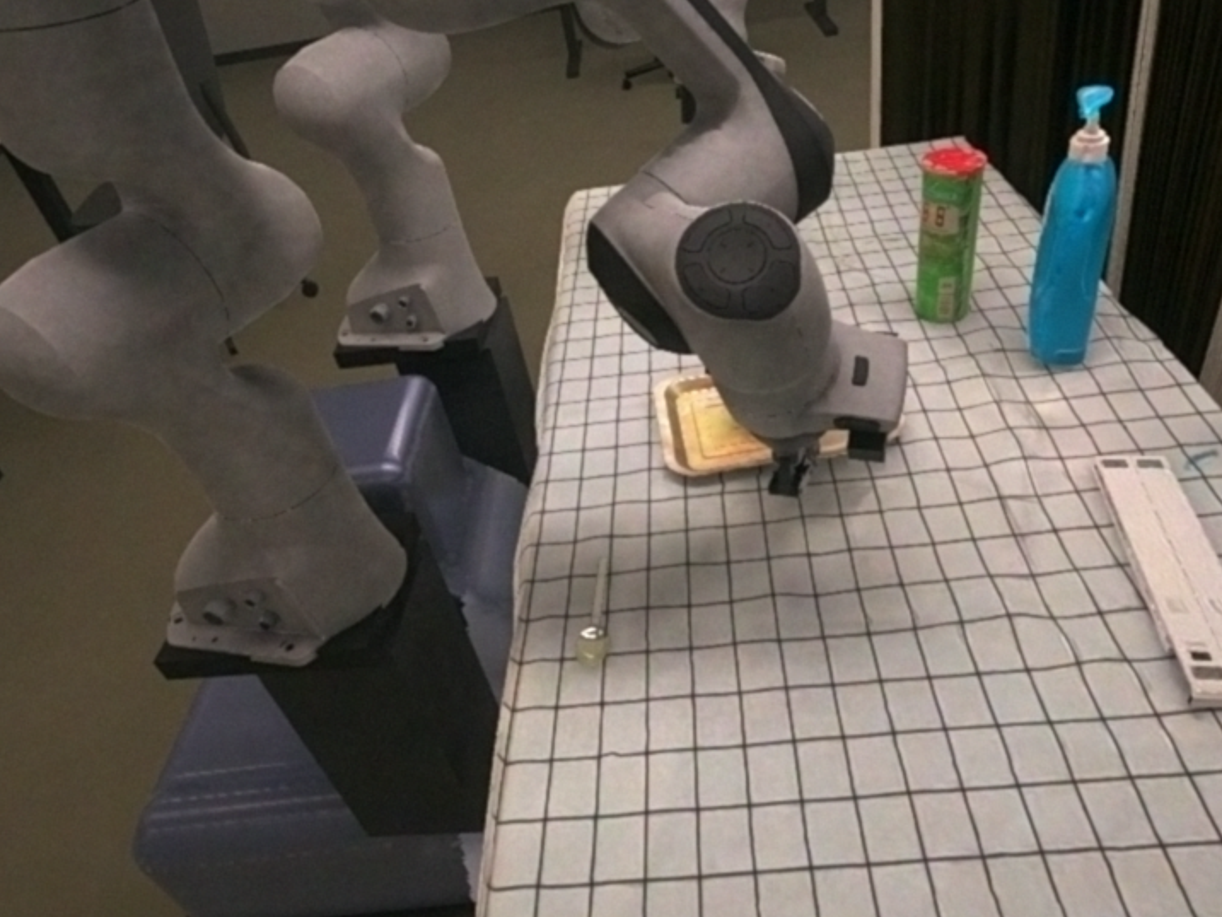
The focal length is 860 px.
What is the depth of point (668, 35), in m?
0.507
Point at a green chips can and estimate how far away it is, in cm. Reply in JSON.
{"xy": [954, 267], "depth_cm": 101.6}
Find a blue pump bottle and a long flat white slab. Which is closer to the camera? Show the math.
Blue pump bottle: pixel (1072, 231), depth ≈ 86.2 cm
Long flat white slab: pixel (1187, 566), depth ≈ 70.8 cm
Comparison: 70.8 < 86.2
Answer: long flat white slab
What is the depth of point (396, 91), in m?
1.001
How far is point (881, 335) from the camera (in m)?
0.588
